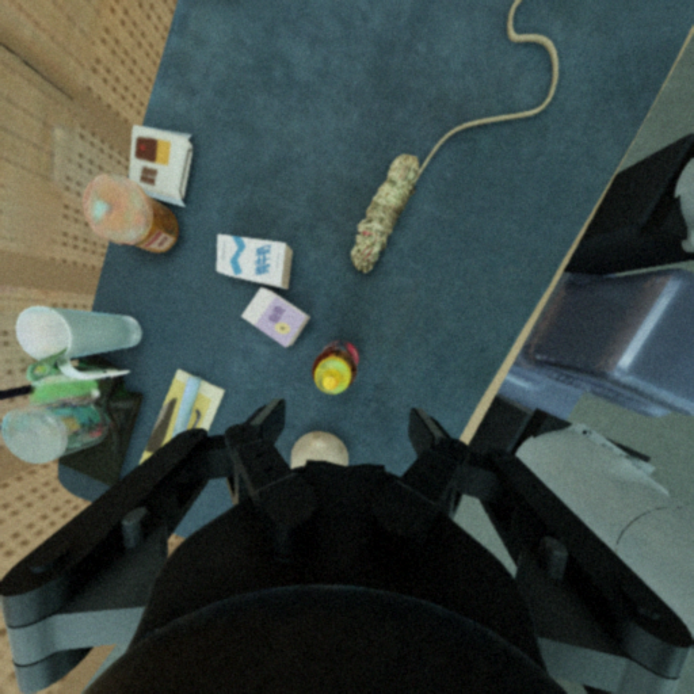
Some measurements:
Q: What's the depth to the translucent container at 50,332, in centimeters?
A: 31.5 centimeters
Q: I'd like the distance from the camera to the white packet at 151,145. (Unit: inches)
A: 12.8 inches
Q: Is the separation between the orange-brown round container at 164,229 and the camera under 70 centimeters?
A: yes
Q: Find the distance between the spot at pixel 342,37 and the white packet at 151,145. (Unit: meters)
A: 0.338 meters
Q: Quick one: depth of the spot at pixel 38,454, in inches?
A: 13.5 inches
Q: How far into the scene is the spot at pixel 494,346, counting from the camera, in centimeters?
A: 37.4 centimeters
